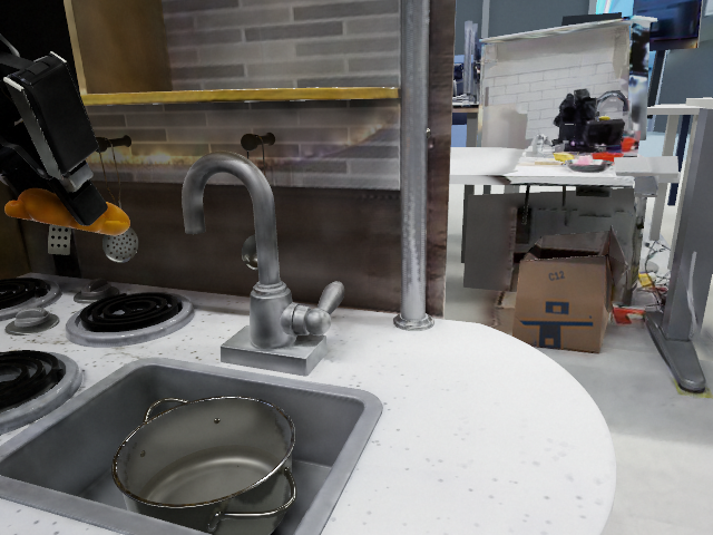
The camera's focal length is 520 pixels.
Is the faucet at column 197, row 217 nearer the camera than the hob knob at column 38, row 314 is? Return a boolean.
=> true
For this image, is the camera closer to point column 221, row 282 or not, when compared with the grey pot at column 234, row 486? Return a boolean.
=> false
Compute the depth of the tap lever at column 304, row 324 in camera coordinates.
=> 47.3 centimeters
how far away is the big carton at column 575, row 314 from the camera in this shot
=> 166.7 centimeters
From where this photo was taken, how far away is point column 707, row 496?
=> 108.5 centimeters
